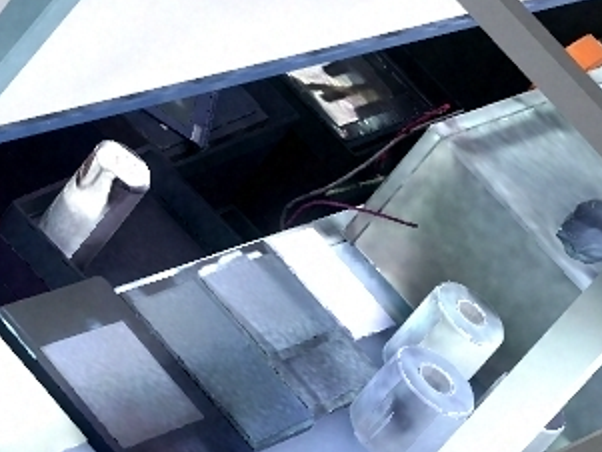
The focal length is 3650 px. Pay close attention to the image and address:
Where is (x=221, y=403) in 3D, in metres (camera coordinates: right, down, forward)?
(-0.077, 0.169, 3.494)

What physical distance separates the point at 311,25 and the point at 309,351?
43.8 cm

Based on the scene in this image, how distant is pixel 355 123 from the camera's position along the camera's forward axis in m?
4.62

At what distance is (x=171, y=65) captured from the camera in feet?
10.43

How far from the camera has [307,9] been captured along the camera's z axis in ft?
10.86

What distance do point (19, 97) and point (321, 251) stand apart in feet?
2.91

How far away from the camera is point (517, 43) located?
2582mm

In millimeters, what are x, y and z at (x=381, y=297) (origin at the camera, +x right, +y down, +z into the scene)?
(84, 75, 3843)

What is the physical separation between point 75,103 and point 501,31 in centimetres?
60.2

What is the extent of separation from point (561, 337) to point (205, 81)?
0.74 metres

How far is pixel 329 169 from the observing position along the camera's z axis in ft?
14.90

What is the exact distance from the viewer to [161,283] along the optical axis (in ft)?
11.76

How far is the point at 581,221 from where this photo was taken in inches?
149.27

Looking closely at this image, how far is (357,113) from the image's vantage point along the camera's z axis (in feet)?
15.22
